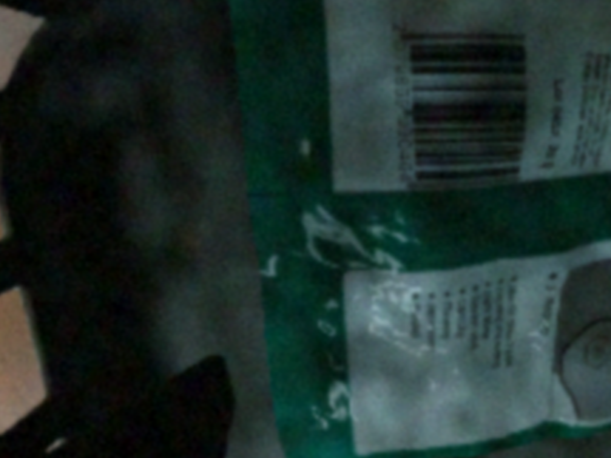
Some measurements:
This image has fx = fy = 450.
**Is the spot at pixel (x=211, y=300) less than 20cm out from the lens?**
yes

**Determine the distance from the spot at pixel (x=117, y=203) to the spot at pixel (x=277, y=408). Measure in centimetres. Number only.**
6.3

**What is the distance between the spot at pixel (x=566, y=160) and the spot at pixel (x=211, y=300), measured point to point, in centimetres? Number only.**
10.0

